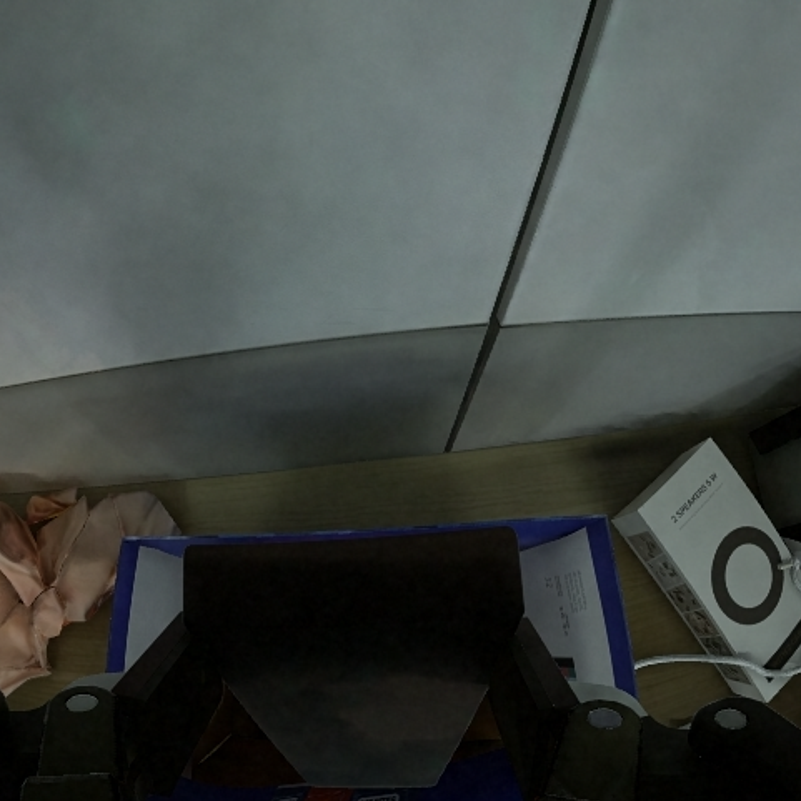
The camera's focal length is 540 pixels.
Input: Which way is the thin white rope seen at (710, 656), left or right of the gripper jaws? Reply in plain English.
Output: Right!
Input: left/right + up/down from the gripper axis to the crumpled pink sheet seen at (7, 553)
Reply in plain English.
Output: It's 0.311 meters to the left and 0.077 meters down.
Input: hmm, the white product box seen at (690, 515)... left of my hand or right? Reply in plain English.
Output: Right.
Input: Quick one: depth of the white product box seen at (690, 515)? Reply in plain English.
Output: Depth: 0.409 meters.
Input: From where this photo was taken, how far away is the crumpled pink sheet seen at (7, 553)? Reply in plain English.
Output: About 0.361 meters.
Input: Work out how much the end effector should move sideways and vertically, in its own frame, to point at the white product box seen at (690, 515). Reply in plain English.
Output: To center the white product box seen at (690, 515) on the tool axis, the gripper moves 0.272 meters to the right and 0.051 meters down.
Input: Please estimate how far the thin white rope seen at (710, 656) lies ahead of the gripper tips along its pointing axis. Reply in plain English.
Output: 0.250 meters or so.
